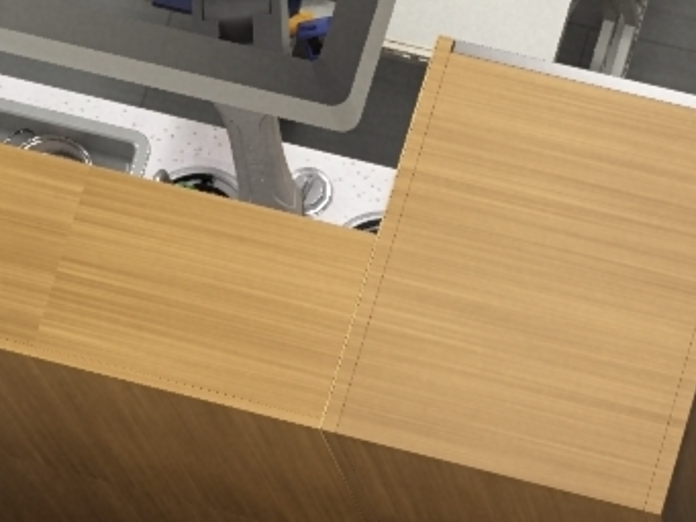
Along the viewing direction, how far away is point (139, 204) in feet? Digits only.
14.8

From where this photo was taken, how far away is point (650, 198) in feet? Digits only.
14.6

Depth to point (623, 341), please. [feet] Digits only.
14.5

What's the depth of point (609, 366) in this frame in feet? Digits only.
14.4

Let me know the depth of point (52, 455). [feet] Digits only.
16.0

